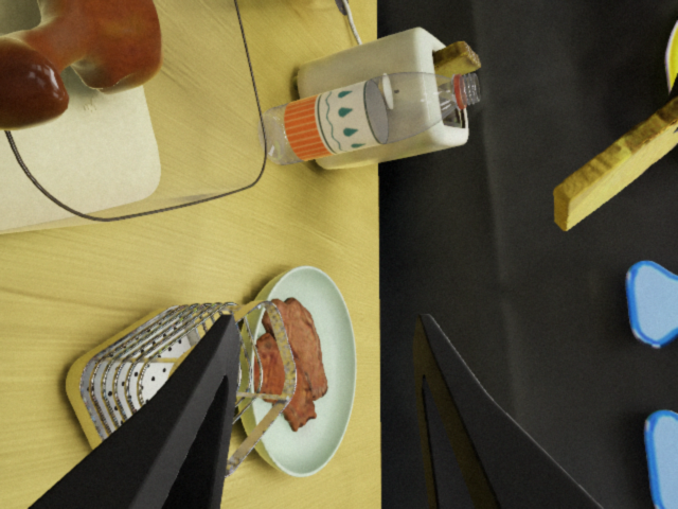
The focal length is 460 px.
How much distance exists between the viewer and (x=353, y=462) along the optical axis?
0.61 meters

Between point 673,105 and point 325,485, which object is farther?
point 325,485

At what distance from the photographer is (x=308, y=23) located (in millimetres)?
615

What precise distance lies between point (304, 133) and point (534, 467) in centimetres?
42.1

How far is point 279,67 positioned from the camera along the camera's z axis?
53.8 centimetres

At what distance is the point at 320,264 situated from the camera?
0.58 meters

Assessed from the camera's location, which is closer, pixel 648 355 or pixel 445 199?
pixel 648 355

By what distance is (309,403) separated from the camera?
1.615 feet

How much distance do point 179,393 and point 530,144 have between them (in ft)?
2.57

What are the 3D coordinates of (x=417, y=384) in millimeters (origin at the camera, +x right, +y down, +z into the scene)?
(20, 33, 119)

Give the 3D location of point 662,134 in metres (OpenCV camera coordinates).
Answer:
(0.242, -0.090, 0.346)

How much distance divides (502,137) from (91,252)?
0.67 meters

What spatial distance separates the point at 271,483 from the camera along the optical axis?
1.485ft

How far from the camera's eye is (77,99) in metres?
0.28

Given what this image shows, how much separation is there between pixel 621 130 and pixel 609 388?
0.39 metres

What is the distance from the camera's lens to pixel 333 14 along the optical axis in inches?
27.11

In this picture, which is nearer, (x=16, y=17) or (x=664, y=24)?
(x=16, y=17)

